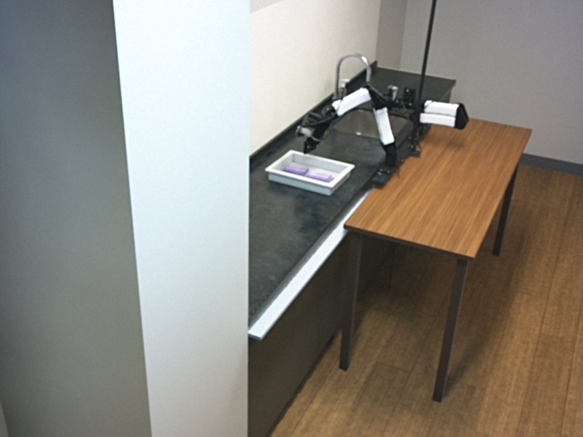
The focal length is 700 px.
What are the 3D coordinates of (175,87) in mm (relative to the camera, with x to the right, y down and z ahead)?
(-290, -327, 1732)

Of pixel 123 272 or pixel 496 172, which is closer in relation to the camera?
pixel 123 272

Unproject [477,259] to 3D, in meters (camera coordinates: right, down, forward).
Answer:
(1.237, 0.271, 4.627)

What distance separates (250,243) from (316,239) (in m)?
0.289

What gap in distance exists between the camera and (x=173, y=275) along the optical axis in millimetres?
1949

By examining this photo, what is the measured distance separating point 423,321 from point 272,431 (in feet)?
3.989

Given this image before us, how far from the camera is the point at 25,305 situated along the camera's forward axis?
204.8 cm

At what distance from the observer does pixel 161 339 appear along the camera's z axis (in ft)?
6.475

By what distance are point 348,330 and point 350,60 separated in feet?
6.869

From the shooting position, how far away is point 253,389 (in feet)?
9.221

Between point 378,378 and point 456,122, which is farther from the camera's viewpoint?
point 456,122

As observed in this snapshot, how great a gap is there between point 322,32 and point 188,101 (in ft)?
8.404

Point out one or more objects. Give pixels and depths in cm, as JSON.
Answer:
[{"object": "tub", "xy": [311, 164], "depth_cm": 365.7}]

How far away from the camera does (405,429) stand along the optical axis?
327.9cm

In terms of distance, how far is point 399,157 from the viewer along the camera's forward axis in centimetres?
374.2

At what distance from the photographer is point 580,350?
3.832m

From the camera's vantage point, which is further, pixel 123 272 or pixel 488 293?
pixel 488 293

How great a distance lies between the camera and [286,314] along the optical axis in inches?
116.82
